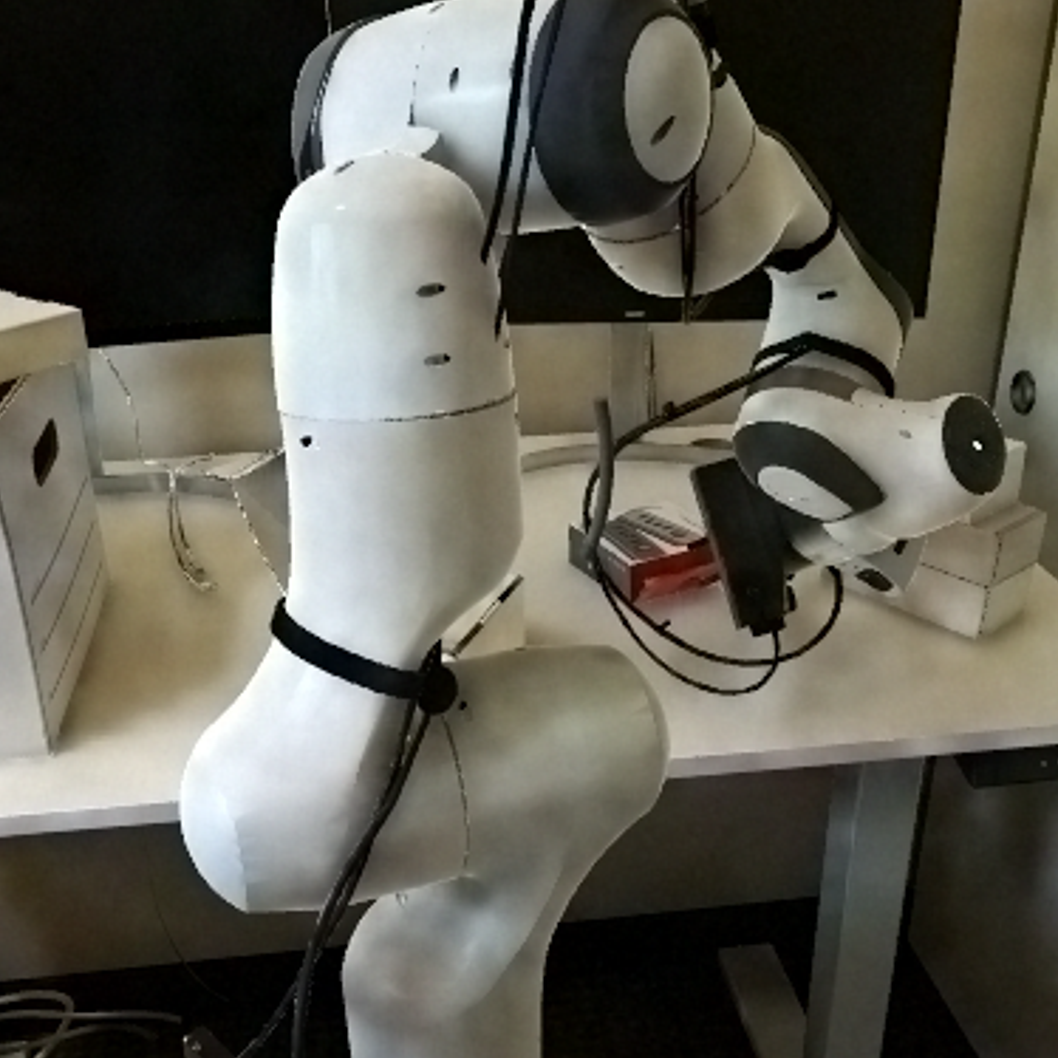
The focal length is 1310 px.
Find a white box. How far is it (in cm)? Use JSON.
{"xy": [957, 547], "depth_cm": 115.0}
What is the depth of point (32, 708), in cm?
100.6
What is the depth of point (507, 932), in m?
0.671
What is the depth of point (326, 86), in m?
0.631
